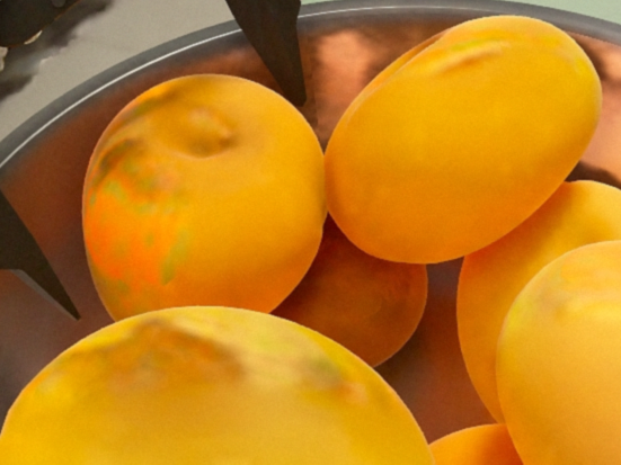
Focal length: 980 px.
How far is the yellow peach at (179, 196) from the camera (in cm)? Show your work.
True size ≈ 7.1 cm
Edge pixels: (82, 202), (325, 189)
Size in the image = √((325 − 82)² + (202 − 189)²) = 243 px
Depth = focal length × true size ÷ size in the image = 980 × 7.1 ÷ 243 = 28.6 cm
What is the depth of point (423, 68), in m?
0.275
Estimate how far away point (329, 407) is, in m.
0.195
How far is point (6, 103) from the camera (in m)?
1.161
